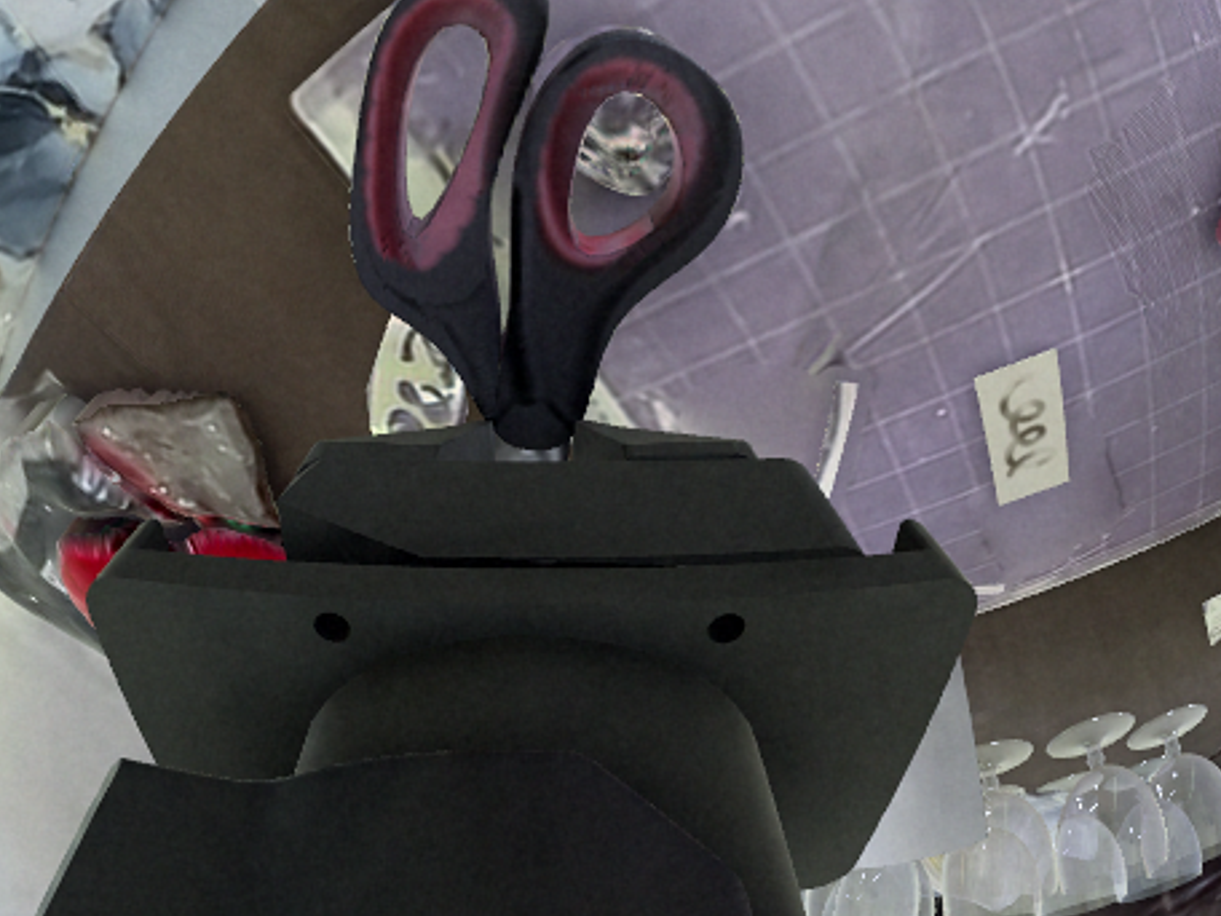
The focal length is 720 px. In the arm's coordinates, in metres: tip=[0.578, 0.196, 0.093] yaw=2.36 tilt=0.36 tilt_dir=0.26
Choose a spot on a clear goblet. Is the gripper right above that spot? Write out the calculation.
Clear goblet: pixel (1104, 812)
Spot straight below the gripper: (571, 313)
Error right in the image ≈ 0.342 m
Error up in the image ≈ -0.254 m
Image right, in the arm's axes = (cos(yaw), sin(yaw)) = (cos(2.36), sin(2.36)) = (-0.710, 0.704)
Image up, in the arm's axes = (-sin(yaw), cos(yaw)) = (-0.704, -0.710)
Move = error right × image right + error up × image up = 0.342 × (-0.710, 0.704) + (-0.254) × (-0.704, -0.710) = (-0.064, 0.421) m
New position = tip + move = (0.578, 0.196) + (-0.064, 0.421) = (0.514, 0.617) m
Distance to move = √((-0.064)² + 0.421²) = 0.426 m
Lined up (within 0.02 m)? 0.426 ≥ 0.02, so no
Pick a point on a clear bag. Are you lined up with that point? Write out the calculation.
Clear bag: pixel (145, 437)
Spot straight below the gripper: (571, 313)
Error right in the image ≈ -0.181 m
Error up in the image ≈ -0.074 m
Image right, in the arm's axes = (cos(yaw), sin(yaw)) = (cos(2.36), sin(2.36)) = (-0.710, 0.704)
Image up, in the arm's axes = (-sin(yaw), cos(yaw)) = (-0.704, -0.710)
Move = error right × image right + error up × image up = -0.181 × (-0.710, 0.704) + (-0.074) × (-0.704, -0.710) = (0.181, -0.075) m
New position = tip + move = (0.578, 0.196) + (0.181, -0.075) = (0.759, 0.121) m
Distance to move = √(0.181² + (-0.075)²) = 0.196 m
Lined up (within 0.02 m)? 0.196 ≥ 0.02, so no
